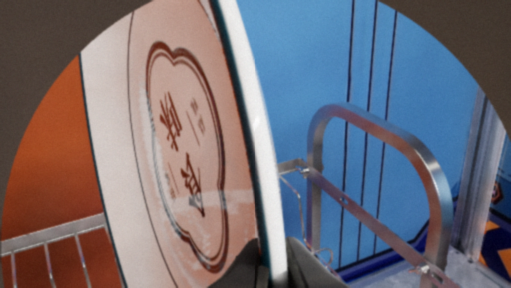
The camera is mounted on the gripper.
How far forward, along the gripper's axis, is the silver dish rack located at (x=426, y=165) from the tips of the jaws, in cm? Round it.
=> I'd say 19 centimetres.
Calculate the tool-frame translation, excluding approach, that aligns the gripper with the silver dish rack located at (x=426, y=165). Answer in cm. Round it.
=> Go 11 centimetres to the right and 6 centimetres down.
